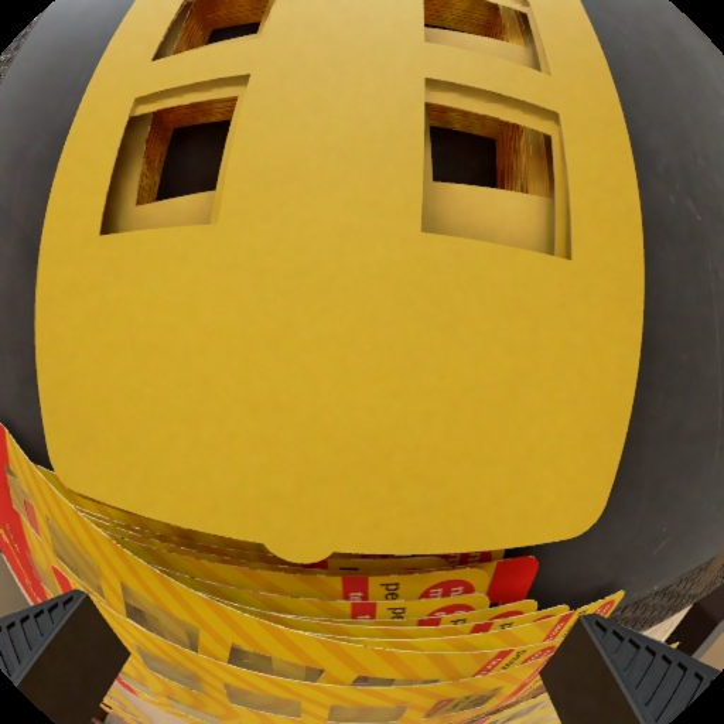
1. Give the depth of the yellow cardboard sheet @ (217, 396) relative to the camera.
2.4 inches
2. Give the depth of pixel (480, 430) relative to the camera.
2.5 inches
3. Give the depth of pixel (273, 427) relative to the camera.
2.5 inches
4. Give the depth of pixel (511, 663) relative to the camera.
3.9 inches
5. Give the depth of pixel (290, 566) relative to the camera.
3.8 inches
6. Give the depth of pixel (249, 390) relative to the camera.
2.4 inches
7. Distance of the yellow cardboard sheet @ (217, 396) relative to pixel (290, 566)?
2.9 inches
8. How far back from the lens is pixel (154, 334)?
2.4 inches
